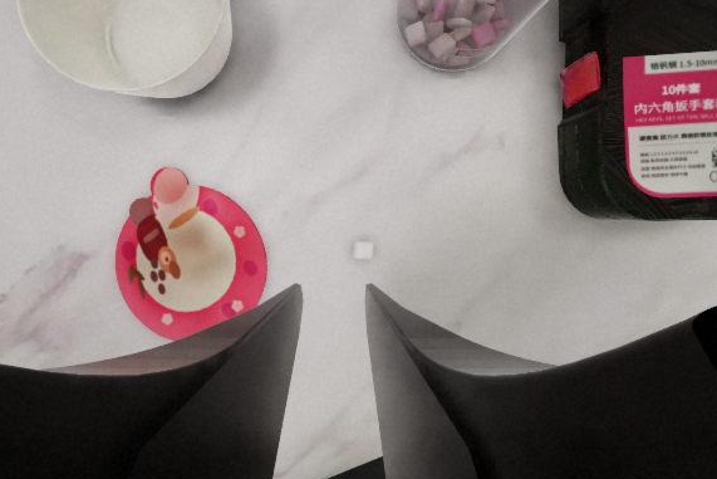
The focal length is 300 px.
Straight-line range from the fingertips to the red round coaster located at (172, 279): 16 cm.
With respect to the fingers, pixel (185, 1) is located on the left.
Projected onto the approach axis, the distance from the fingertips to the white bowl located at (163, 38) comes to 17 cm.
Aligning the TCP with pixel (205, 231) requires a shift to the left.
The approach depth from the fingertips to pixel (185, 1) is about 19 cm.
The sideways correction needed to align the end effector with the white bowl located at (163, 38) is 13 cm left.
